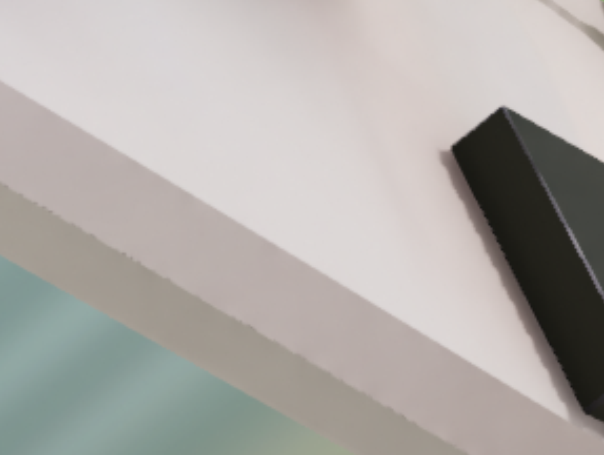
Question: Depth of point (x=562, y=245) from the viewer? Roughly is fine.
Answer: 5 ft

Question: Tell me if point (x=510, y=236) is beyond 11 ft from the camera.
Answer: No

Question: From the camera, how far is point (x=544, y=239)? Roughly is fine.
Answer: 5 ft

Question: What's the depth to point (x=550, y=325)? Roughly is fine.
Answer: 5 ft

